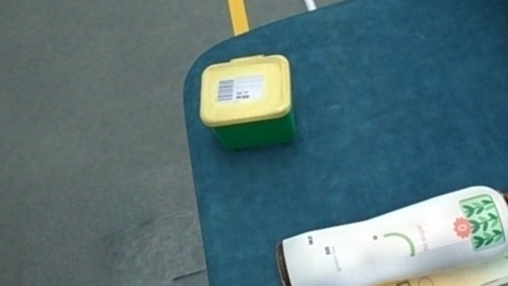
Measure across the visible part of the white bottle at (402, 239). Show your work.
True span ≈ 5.7 cm
Opposite edges: (395, 210), (413, 276)
Apparent span = √((413 − 395)² + (276 − 210)²) = 68 px
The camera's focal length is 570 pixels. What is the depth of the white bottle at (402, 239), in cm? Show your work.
Distance from the camera = focal length × true span ÷ apparent span = 570 × 5.7 ÷ 68 = 47.8 cm
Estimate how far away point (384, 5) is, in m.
0.68
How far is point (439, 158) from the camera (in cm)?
56.8
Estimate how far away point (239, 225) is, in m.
0.57
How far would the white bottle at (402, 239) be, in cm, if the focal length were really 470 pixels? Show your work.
Distance from the camera = focal length × true span ÷ apparent span = 470 × 5.7 ÷ 68 = 39.4 cm
